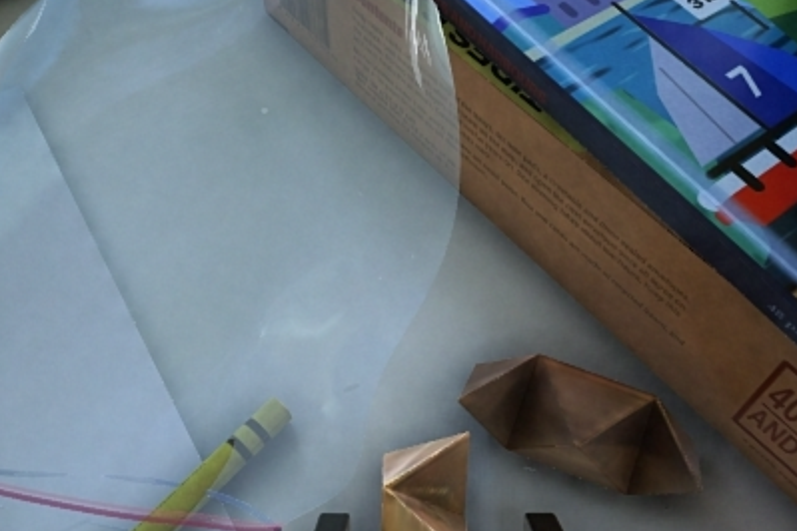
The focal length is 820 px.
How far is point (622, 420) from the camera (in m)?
0.208
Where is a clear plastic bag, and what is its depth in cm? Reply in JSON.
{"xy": [72, 324], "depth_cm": 17.2}
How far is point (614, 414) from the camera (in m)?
0.208
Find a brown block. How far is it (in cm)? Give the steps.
Pixel: (570, 428)
Edges: (467, 380), (698, 467)
Size in the image = √((698 - 467)² + (467 - 380)²) = 247 px
Actual size ≈ 6.1 cm
Depth = focal length × actual size / size in the image = 820 × 6.1 / 247 = 20.3 cm
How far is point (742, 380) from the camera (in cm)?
20.5
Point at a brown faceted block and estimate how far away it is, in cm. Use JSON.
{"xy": [412, 484], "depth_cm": 20.1}
